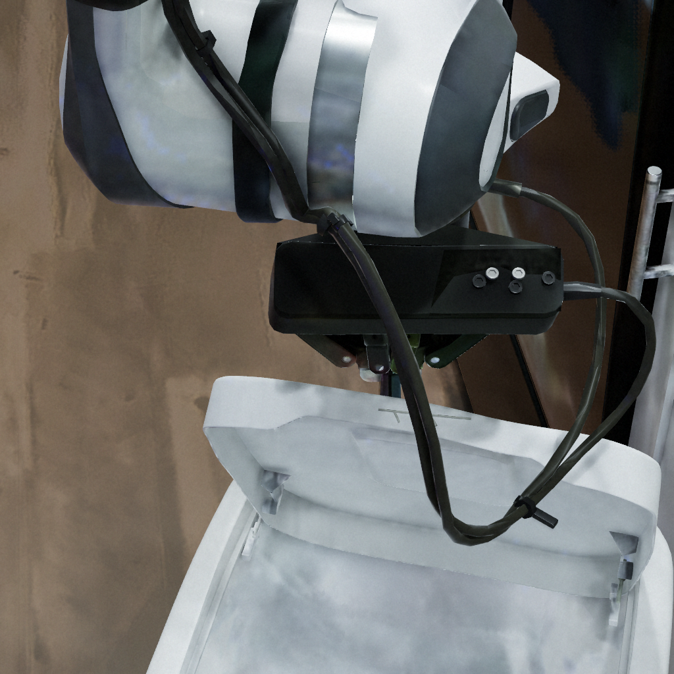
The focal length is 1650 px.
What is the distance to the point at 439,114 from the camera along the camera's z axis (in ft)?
2.088

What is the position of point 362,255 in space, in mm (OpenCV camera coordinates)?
(10, -32, 646)

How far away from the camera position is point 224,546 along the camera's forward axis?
1.105 meters

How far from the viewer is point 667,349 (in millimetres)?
1330

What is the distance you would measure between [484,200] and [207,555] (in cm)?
85.3

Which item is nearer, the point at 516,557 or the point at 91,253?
the point at 516,557

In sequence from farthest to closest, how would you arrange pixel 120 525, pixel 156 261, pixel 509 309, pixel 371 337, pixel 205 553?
pixel 156 261 > pixel 120 525 > pixel 205 553 > pixel 371 337 > pixel 509 309

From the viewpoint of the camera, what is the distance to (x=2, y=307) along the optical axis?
84.36 inches

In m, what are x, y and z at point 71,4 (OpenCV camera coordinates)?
(-0.096, -0.121, 0.600)

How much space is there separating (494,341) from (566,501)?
0.836 m

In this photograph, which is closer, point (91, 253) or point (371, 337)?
point (371, 337)

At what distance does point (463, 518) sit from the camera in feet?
3.753

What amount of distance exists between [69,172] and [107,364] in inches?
15.92

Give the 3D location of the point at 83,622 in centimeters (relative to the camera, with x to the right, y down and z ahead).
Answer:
(-27.2, 30.6, 177.2)

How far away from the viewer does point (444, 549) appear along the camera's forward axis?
3.839ft

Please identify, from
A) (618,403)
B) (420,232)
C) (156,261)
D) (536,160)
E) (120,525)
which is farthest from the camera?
(156,261)

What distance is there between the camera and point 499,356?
6.037ft

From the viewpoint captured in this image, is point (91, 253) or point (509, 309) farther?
point (91, 253)

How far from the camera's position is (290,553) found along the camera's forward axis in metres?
1.182

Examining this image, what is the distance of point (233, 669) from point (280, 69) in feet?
2.074

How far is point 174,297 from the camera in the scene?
215.8cm

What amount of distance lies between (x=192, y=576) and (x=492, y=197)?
0.832 metres

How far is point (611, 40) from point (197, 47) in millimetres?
726
